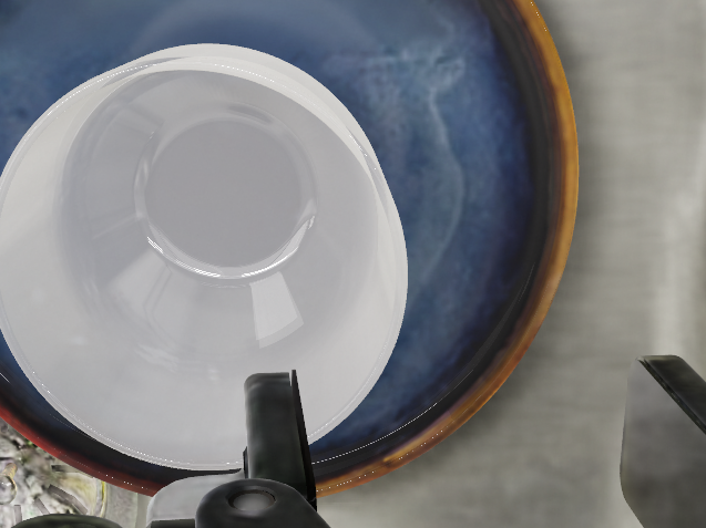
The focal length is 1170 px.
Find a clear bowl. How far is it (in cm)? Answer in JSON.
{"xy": [183, 156], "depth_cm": 38.1}
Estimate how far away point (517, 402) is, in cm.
42.0
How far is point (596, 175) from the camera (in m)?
0.38
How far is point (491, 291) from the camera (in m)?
0.39
